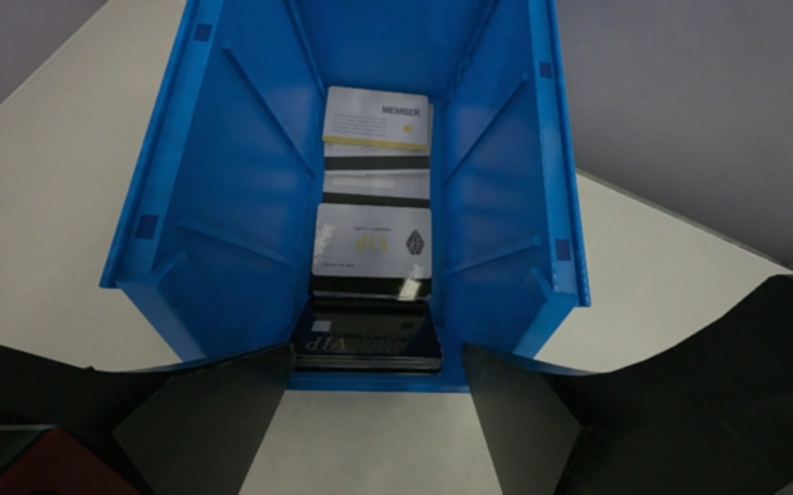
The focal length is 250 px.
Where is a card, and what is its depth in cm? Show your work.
Pixel: (395, 253)
Opposite edges: (315, 238), (431, 244)
Size in the image = √((431 - 315)² + (244 - 238)²) = 116 px
Real size ≈ 8.6 cm
Depth = focal length × real size / size in the image = 250 × 8.6 / 116 = 18.5 cm
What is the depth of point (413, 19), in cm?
17.2
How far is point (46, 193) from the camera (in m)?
0.191
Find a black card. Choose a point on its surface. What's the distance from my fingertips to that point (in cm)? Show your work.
Where the fingertips would meet: pixel (375, 339), depth ≈ 12.7 cm
Black card: pixel (352, 316), depth ≈ 16.6 cm
Ahead = object depth - fingertip depth = 16.6 - 12.7 = 3.9 cm
Right of the fingertips ≈ -1.8 cm
Down from the fingertips ≈ 0.0 cm
Distance = √(ahead² + right² + down²) = √(3.9² + (-1.8)² + 0.0²) = 4.3 cm
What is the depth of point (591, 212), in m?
0.222
